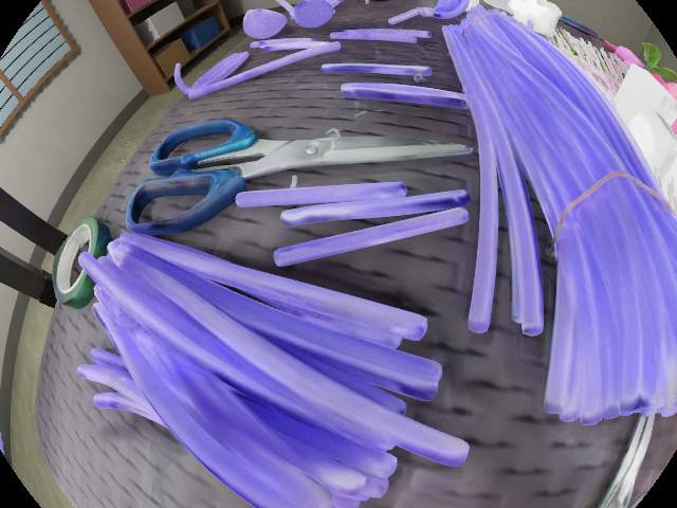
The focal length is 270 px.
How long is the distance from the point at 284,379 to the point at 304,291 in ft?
0.091

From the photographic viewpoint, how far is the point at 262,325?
79 millimetres

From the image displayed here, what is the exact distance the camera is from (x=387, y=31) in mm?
176

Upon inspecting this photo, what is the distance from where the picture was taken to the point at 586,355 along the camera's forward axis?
54 millimetres

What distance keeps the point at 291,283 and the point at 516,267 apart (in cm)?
7.8

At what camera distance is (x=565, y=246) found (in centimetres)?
7.0

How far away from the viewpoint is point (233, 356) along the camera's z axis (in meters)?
0.067

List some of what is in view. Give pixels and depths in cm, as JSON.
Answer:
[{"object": "purple petal", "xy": [441, 10], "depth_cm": 19.5}, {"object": "blue handled scissors", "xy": [300, 152], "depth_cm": 11.5}]

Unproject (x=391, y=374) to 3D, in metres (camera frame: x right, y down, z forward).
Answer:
(0.015, 0.034, 0.071)

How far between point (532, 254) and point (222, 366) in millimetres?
104

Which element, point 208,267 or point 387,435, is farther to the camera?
point 208,267

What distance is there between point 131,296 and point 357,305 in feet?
0.242

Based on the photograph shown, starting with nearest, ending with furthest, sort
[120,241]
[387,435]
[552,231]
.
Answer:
[387,435] < [552,231] < [120,241]

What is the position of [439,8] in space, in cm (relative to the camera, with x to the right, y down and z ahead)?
(11.1, -26.9, 19.4)

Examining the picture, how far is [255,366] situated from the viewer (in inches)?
2.60

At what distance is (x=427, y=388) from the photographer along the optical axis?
68 mm

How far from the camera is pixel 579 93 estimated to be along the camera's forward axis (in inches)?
2.90

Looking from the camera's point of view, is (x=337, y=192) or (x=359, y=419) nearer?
(x=359, y=419)
